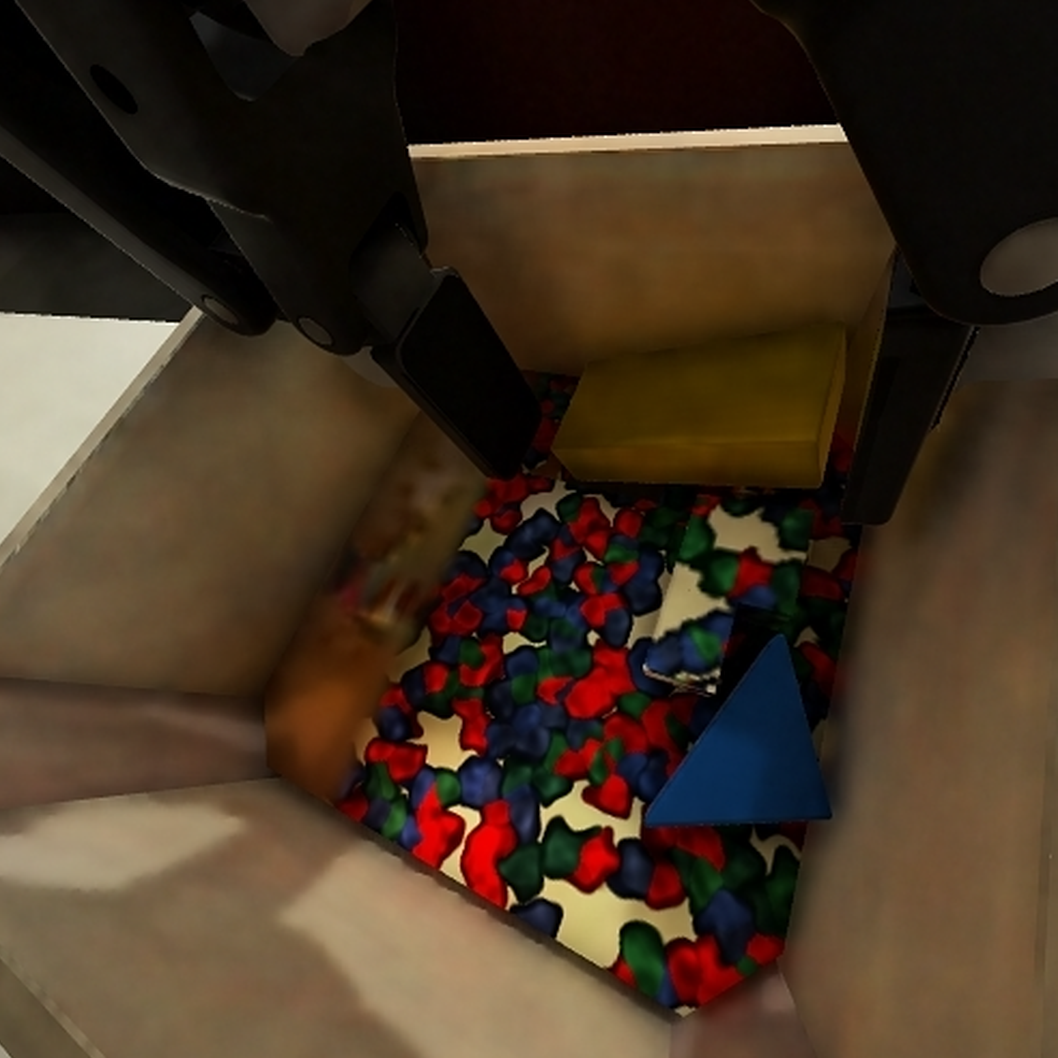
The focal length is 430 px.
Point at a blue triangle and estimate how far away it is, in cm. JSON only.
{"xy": [717, 788], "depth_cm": 7.0}
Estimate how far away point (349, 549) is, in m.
0.117
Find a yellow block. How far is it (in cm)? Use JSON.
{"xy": [712, 429], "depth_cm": 8.6}
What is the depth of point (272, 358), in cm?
9.0
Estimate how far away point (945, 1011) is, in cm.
3.4
